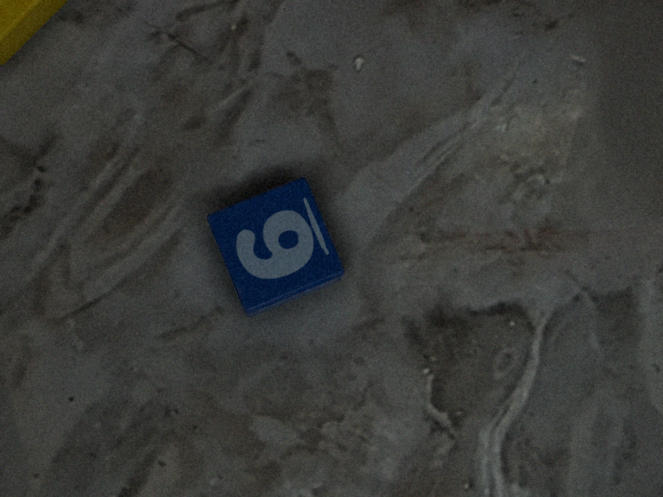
What's the depth to the blue square block at column 287, row 229?
(A) 26 inches
(B) 12 inches
(C) 124 inches
(D) 56 inches
-> (B)
I'm checking: the point at column 350, row 181 further than 6 inches from the camera?
(A) No
(B) Yes
-> (B)
Determine the distance from the blue square block at column 287, row 229 to the point at column 363, row 213. Answer in inches. Roughly is fine.
-> 1 inch
How far apart are the point at column 111, row 311 and the point at column 396, row 97 in real space, point to point?
(A) 17 inches
(B) 4 inches
(C) 2 inches
(D) 8 inches
-> (B)
depth of the point at column 363, row 213
(A) 21 inches
(B) 59 inches
(C) 35 inches
(D) 12 inches
-> (D)
